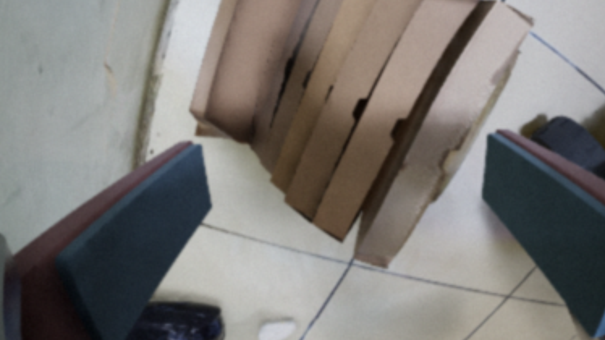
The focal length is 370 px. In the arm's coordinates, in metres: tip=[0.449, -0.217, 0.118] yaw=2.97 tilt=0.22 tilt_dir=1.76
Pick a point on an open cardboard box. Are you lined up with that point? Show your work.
Open cardboard box: pixel (356, 183)
Going straight down, the gripper lands at: (323, 51)
Error right in the image: about 0.015 m
Error up in the image: about -0.073 m
Image right, in the arm's axes = (cos(yaw), sin(yaw)) = (cos(2.97), sin(2.97)) = (-0.985, 0.171)
Image up, in the arm's axes = (-sin(yaw), cos(yaw)) = (-0.171, -0.985)
Move = error right * image right + error up * image up = 0.015 * (-0.985, 0.171) + (-0.073) * (-0.171, -0.985) = (-0.002, 0.074) m
Target = tip + move = (0.449, -0.217) + (-0.002, 0.074) = (0.447, -0.143) m
Length of the move = sqrt((-0.002)^2 + 0.074^2) = 0.074 m
Lined up (within 0.02 m)? 0.074 >= 0.02, so no
